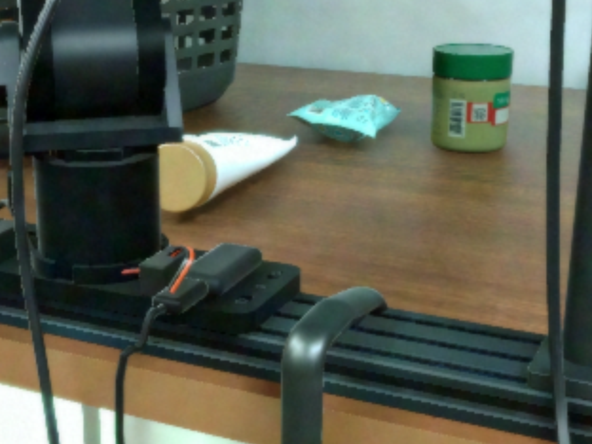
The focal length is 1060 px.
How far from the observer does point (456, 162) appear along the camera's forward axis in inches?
34.27

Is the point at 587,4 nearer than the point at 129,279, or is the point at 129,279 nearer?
the point at 129,279

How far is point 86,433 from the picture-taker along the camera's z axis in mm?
1499

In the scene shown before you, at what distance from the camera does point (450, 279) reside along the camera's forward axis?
0.614 m

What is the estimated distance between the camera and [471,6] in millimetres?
1205

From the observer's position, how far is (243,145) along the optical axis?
83.0 centimetres

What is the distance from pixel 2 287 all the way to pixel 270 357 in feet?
0.472

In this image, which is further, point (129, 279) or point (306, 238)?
point (306, 238)

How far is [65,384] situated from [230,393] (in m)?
0.092

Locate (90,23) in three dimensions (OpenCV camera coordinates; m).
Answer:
(-0.099, -0.095, 0.506)

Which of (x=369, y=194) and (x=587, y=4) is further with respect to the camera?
(x=587, y=4)

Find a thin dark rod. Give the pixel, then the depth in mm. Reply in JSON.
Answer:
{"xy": [558, 59], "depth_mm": 398}

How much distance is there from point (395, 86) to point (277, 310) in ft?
2.358

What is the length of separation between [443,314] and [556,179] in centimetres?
17.0

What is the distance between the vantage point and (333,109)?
0.928 metres

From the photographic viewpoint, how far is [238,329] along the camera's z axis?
0.481 meters

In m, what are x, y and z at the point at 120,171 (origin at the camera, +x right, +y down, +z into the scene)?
(-0.083, -0.024, 0.502)

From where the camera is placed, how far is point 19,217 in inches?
19.14
